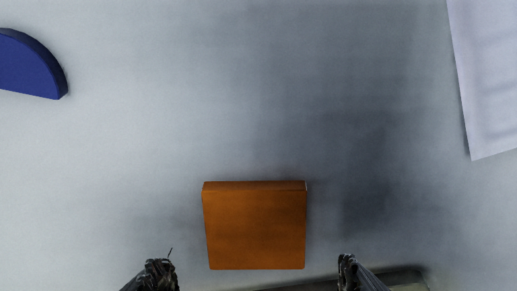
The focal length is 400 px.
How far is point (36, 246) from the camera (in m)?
0.114
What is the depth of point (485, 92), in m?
0.088
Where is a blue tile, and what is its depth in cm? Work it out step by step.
Position in the image: (36, 78)
Edge pixels: (27, 94), (38, 40)
Size in the image = sqrt((38 - 27)^2 + (94 - 40)^2) = 55 px
Actual size: about 1.2 cm
Depth = focal length * actual size / size in the image = 400 * 1.2 / 55 = 8.7 cm
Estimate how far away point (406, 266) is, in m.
0.114
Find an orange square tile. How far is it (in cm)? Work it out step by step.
Position in the image: (237, 214)
Edge pixels: (204, 225), (306, 225)
Size in the image = 306 - 204 = 102 px
Actual size: about 2.6 cm
Depth = focal length * actual size / size in the image = 400 * 2.6 / 102 = 10.2 cm
